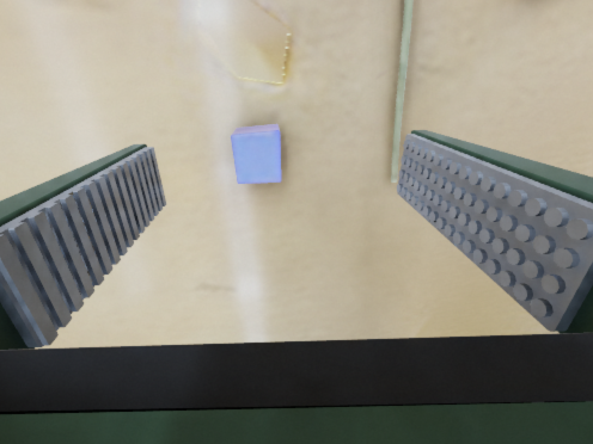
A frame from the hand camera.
**Is the surface at (x=368, y=412) less than 0.035 meters away from where the picture was taken? (Y/N)**
Y

**Is the purple cube near (x=262, y=142) less than 0.4 meters away from where the picture was taken? (Y/N)**
Y

**Is the surface at (x=546, y=324) less than 0.08 meters away from where the picture was taken? (Y/N)**
Y

**Is the surface at (x=474, y=230) less than 0.04 meters away from where the picture was taken? (Y/N)**
N

**Is the surface at (x=89, y=439) less than 0.04 meters away from where the picture was taken? (Y/N)**
Y

**Is the surface at (x=403, y=91) less than 0.42 meters away from where the picture was taken? (Y/N)**
Y

**Work out which of the surface at (x=496, y=401) and the surface at (x=560, y=216) is closer to the camera.**
The surface at (x=496, y=401)

**Estimate the real-world distance between the surface at (x=368, y=412) and the purple cube near (x=262, y=142). I need it in m.**
0.157 meters

